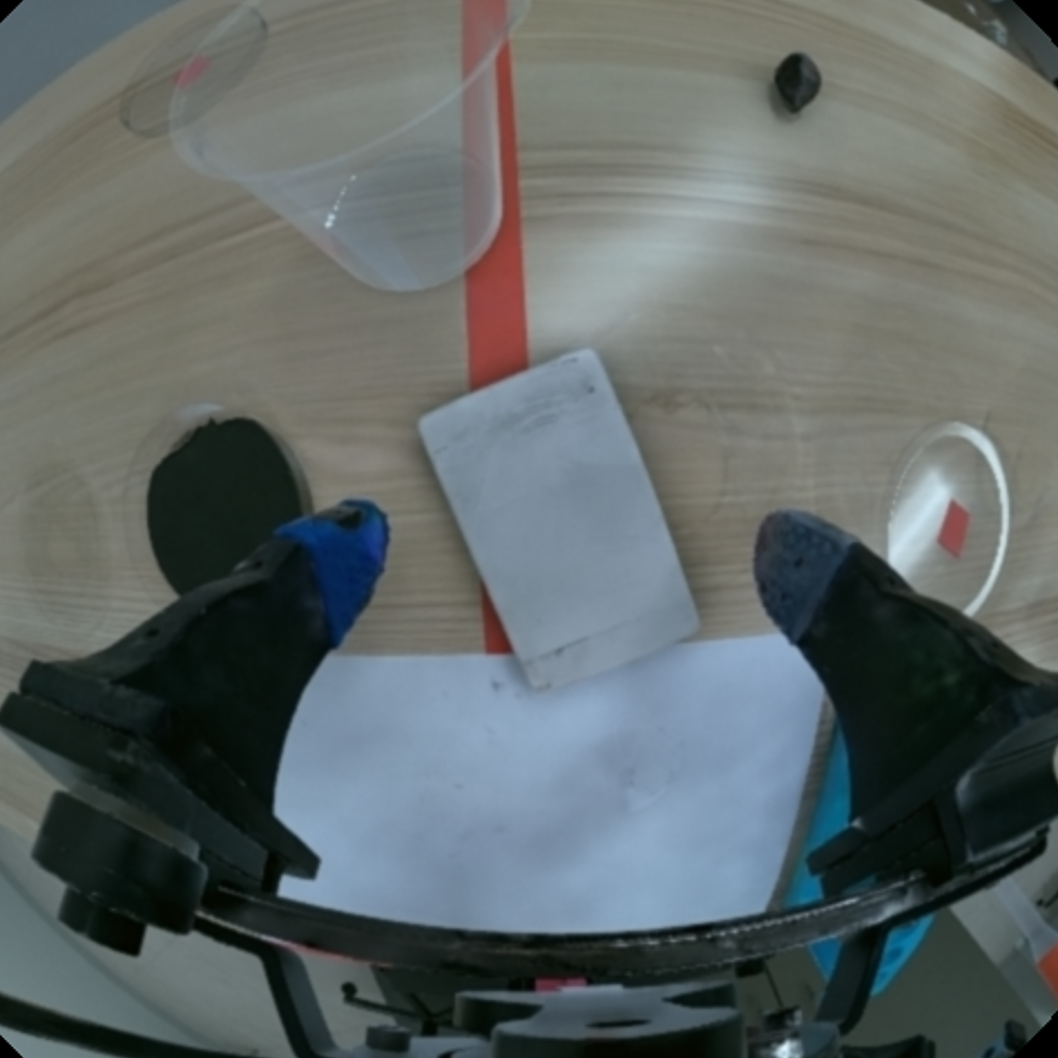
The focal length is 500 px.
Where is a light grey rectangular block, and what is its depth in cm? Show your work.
Pixel: (565, 469)
Edges: (503, 379), (622, 664)
Apparent span = √((622 - 503)² + (664 - 379)²) = 309 px
Real span ≈ 10.1 cm
Depth = focal length · real span / apparent span = 500 · 10.1 / 309 = 16.3 cm
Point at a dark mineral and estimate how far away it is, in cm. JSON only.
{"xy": [791, 74], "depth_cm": 12.2}
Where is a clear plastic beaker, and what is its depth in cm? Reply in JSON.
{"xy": [387, 143], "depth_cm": 7.0}
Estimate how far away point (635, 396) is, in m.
0.16
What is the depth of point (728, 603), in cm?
17.1
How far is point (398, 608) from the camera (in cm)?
17.4
